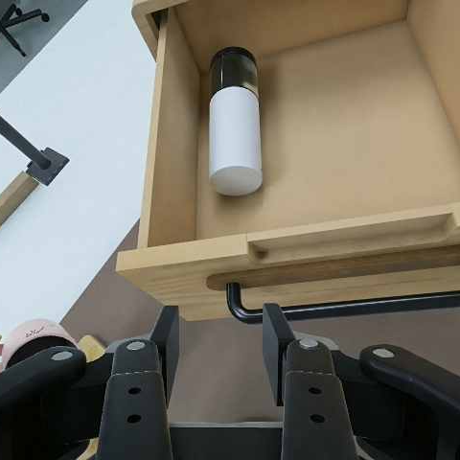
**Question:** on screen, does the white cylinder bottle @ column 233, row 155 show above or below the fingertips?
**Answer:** above

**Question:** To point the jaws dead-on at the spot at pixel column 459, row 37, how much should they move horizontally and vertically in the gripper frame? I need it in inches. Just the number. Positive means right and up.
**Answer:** [9, 7]

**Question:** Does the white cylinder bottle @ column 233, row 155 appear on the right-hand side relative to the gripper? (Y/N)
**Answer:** Y

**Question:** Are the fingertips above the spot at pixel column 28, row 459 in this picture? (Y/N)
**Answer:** Y

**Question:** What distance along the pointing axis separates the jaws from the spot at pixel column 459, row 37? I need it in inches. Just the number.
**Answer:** 8

